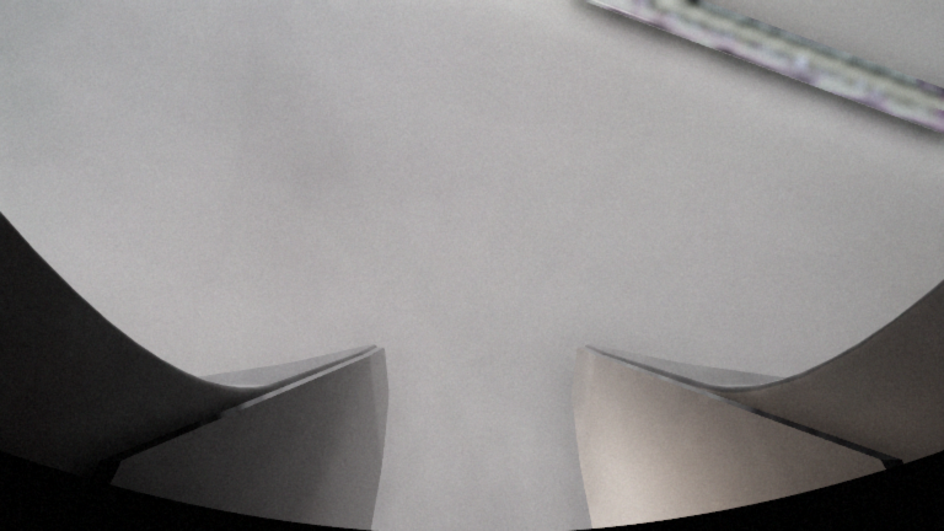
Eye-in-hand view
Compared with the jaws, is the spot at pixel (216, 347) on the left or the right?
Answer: Looks like left.
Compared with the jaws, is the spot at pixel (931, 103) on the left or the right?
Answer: Looks like right.
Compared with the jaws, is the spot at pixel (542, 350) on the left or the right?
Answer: Looks like right.
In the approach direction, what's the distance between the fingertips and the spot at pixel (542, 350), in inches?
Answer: 1.5 in in the pointing direction.
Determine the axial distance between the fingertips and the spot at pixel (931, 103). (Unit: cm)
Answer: 10.3 cm ahead.
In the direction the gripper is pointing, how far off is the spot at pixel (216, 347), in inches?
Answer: Roughly 1.3 in ahead of the tips.
